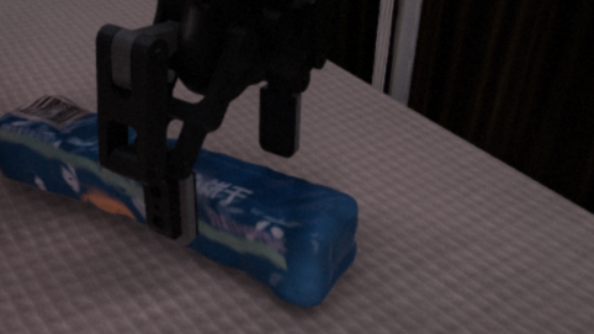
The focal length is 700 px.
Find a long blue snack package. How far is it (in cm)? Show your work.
Location: (263, 229)
Edges: (253, 278), (286, 175)
Size in the image = sqrt((286 - 253)**2 + (278 - 175)**2) = 108 px
Actual size ~ 5.6 cm
Distance from the camera = focal length * actual size / size in the image = 700 * 5.6 / 108 = 36.3 cm
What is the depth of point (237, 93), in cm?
31.3
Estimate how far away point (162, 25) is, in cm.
27.1
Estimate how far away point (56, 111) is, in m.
0.405
